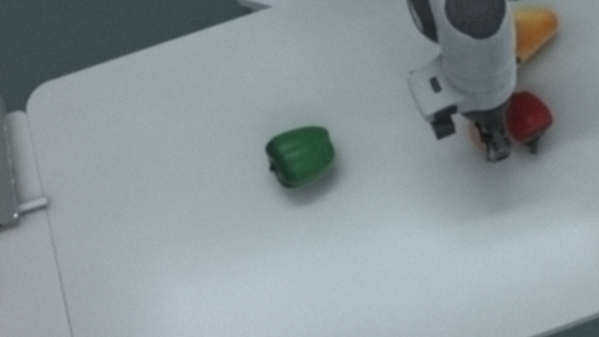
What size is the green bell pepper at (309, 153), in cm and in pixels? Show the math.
Physical size ≈ 9.0 cm
Opposite edges: (269, 167), (333, 146)
Size in pixels = √((333 − 269)² + (167 − 146)²) = 67 px
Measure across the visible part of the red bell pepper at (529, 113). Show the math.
Physical size ≈ 7.0 cm
Opposite edges: (513, 142), (538, 97)
Size in pixels = √((538 − 513)² + (142 − 97)²) = 51 px
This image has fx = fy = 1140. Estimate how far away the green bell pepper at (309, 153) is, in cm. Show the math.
Depth = focal length × physical size ÷ size in pixels = 1140 × 9.0 ÷ 67 = 153.1 cm
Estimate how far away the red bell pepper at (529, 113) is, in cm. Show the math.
Depth = focal length × physical size ÷ size in pixels = 1140 × 7.0 ÷ 51 = 156.5 cm
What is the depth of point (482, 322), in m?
1.467
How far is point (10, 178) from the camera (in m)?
1.592
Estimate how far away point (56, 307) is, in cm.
152.2
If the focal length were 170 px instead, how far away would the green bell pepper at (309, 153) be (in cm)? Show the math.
Depth = focal length × physical size ÷ size in pixels = 170 × 9.0 ÷ 67 = 22.8 cm
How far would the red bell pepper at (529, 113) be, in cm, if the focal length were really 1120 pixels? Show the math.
Depth = focal length × physical size ÷ size in pixels = 1120 × 7.0 ÷ 51 = 153.7 cm
